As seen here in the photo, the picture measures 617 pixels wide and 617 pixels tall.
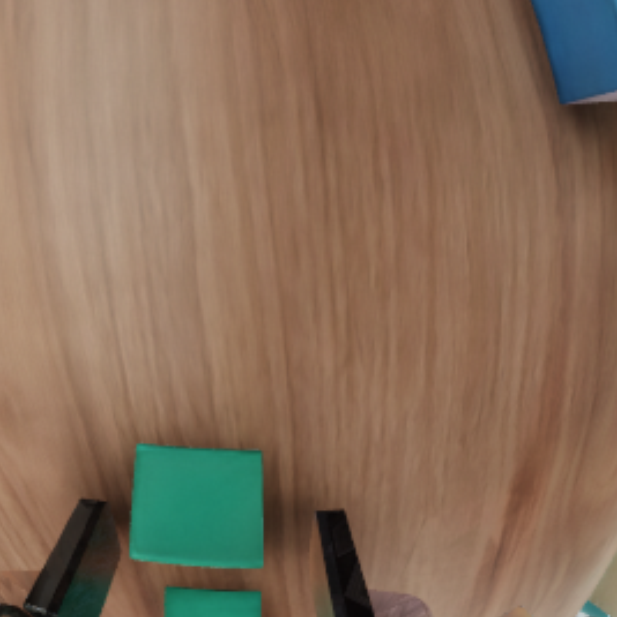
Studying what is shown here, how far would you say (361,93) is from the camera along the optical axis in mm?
75

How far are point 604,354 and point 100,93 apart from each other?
14.6cm

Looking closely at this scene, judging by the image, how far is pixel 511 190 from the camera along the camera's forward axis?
8.4 centimetres

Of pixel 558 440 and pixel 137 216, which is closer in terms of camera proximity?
pixel 137 216

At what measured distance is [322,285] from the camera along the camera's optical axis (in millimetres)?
84

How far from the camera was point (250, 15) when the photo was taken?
2.65 inches

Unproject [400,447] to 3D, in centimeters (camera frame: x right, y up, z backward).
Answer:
(2.3, -3.5, -9.8)

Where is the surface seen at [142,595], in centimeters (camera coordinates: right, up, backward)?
(-4.9, -9.7, -10.7)

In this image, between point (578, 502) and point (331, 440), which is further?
point (578, 502)

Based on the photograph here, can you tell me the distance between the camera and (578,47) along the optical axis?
2.55 inches

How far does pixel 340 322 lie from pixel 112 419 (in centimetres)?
5.7

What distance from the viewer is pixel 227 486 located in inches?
3.42

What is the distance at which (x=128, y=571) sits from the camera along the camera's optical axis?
0.338 feet

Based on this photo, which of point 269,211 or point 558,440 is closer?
point 269,211

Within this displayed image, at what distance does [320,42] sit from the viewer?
0.232 ft

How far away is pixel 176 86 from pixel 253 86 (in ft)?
0.050

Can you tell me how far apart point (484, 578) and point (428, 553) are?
0.123 feet
